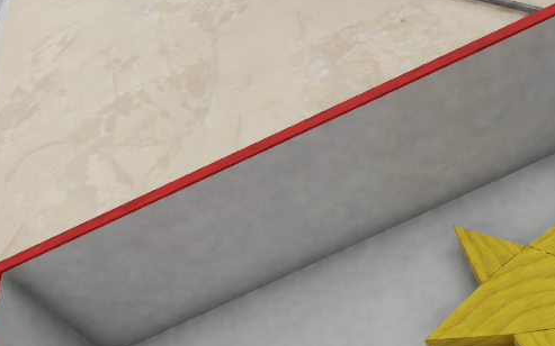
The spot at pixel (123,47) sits 44 centimetres from the camera.
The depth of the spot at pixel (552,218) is 19 centimetres.
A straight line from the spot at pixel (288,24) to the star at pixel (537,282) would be 25 centimetres long.
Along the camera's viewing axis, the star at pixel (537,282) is 16 centimetres out.
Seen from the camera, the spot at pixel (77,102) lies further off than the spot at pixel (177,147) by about 8 centimetres.
